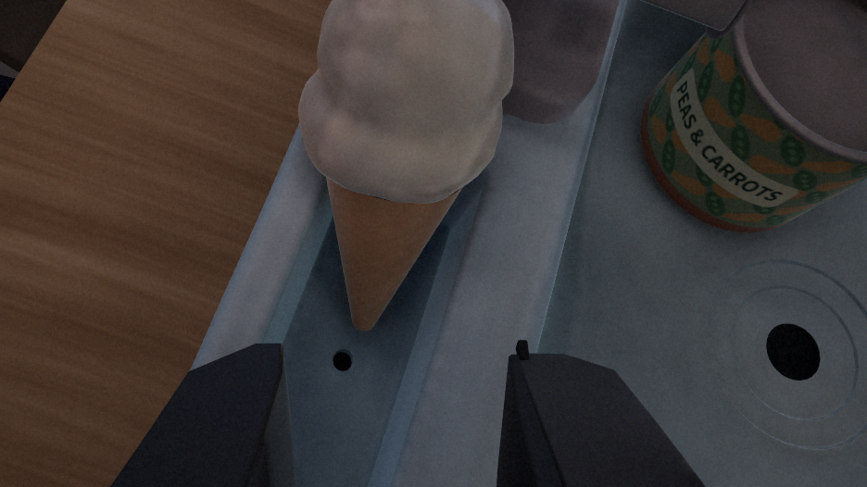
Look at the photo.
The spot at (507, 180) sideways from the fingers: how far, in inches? right by 1 in
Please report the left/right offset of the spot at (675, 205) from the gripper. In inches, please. right by 4 in
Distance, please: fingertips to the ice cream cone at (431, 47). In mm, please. ~64 mm
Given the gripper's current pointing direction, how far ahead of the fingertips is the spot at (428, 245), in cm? ~11 cm
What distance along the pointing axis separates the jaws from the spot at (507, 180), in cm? ~9 cm
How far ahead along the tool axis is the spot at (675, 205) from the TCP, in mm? ~145 mm
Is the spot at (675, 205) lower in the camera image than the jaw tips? no
